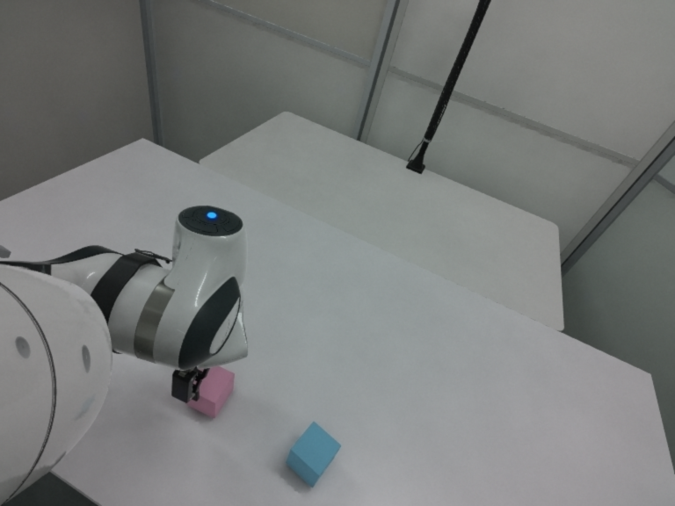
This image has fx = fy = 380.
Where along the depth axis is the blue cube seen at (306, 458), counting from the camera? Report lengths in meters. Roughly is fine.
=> Around 0.6 m.
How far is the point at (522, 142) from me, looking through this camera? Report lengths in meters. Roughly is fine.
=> The point at (522, 142) sits about 1.4 m away.
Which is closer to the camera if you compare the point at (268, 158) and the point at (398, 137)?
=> The point at (268, 158) is closer to the camera.
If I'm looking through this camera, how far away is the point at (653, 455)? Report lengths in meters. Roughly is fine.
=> Approximately 0.8 m.
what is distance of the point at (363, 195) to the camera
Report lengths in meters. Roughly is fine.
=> The depth is 1.3 m.
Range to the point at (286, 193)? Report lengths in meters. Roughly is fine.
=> Looks like 1.2 m.
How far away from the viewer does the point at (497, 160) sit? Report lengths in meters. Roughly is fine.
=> The depth is 1.4 m.
